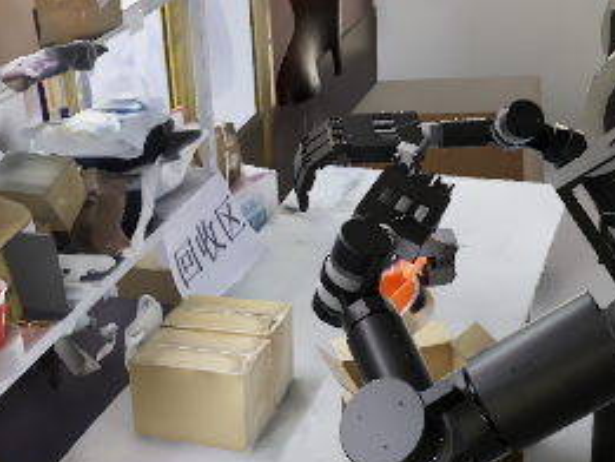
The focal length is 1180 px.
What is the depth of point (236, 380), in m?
1.809
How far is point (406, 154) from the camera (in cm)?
203.2
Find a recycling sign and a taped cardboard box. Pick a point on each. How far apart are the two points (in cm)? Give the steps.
Recycling sign: at (227, 255), depth ≈ 239.7 cm
Taped cardboard box: at (217, 383), depth ≈ 182.1 cm
Difference in the image plane ≈ 13.5 cm
Depth difference = 239.7 - 182.1 = 57.6 cm
Straight-line distance = sqrt(difference in the image plane^2 + depth difference^2) = sqrt(13.5^2 + 57.6^2) = 59.2 cm
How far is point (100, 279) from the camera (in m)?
2.013
